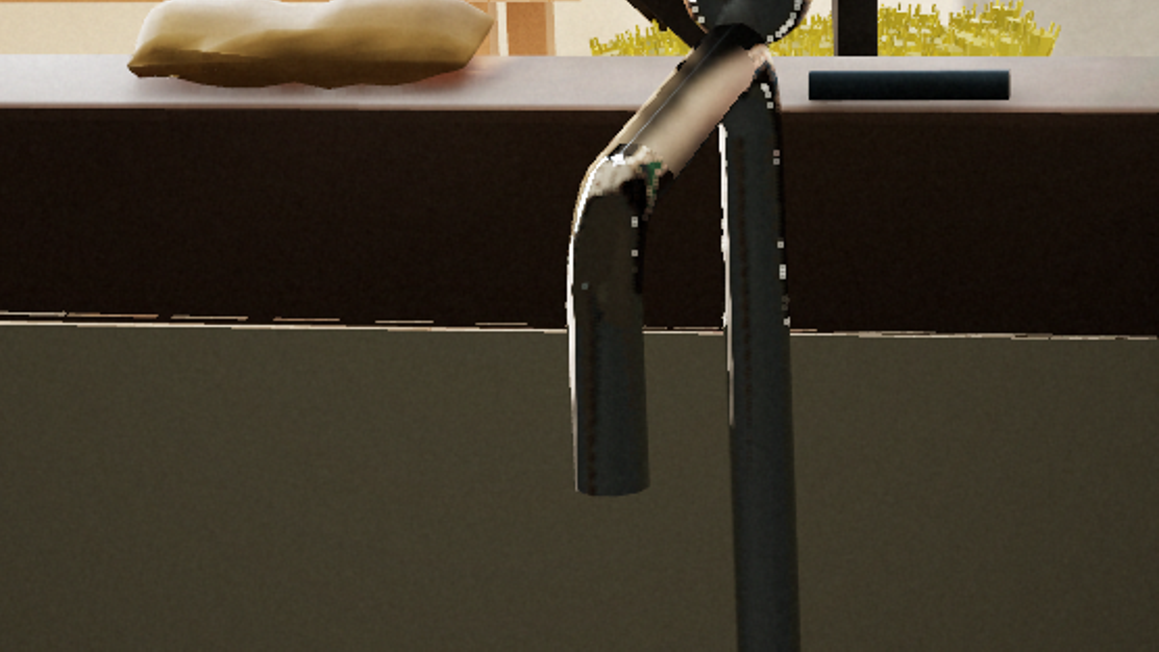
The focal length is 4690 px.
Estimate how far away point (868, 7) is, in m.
1.117
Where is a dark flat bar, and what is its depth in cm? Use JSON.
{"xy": [989, 80], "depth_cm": 102.9}
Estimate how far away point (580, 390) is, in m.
0.832
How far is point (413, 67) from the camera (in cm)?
106.7
